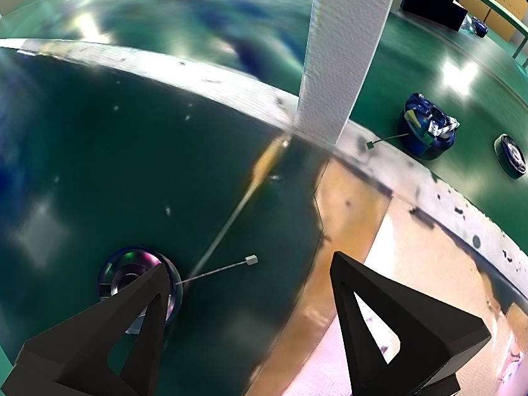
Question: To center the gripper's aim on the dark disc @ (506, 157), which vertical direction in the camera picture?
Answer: up

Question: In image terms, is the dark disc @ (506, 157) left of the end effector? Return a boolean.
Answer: false

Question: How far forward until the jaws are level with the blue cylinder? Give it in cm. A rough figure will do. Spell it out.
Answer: ten centimetres

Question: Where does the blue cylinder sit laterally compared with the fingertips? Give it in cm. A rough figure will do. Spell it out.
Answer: right: sixteen centimetres

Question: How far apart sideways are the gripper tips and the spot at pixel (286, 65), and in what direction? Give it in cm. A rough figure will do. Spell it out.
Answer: right: five centimetres

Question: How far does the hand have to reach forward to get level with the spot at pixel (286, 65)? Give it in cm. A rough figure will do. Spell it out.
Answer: twenty-two centimetres

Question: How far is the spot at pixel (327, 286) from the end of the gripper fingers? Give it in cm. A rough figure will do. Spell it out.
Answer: eight centimetres

